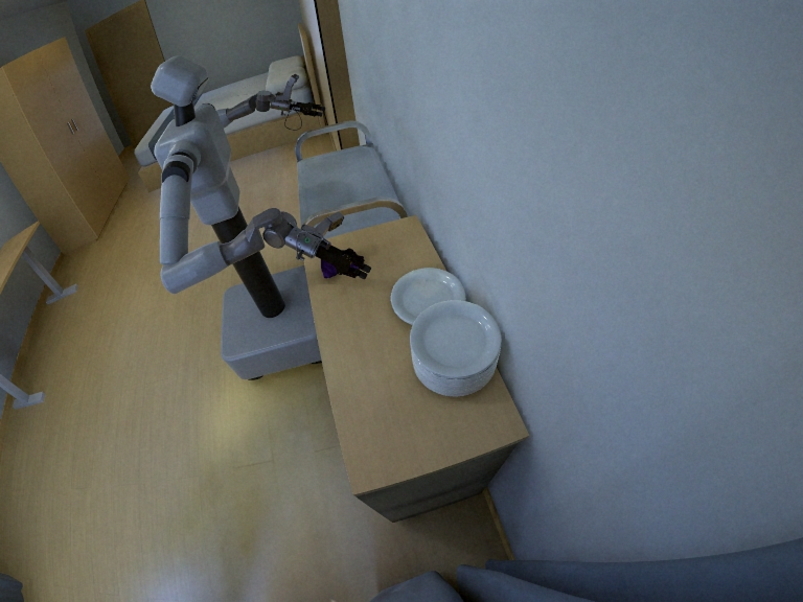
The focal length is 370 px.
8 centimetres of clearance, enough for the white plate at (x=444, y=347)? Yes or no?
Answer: No.
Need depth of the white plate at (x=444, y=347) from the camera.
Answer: Approx. 79.4 centimetres.
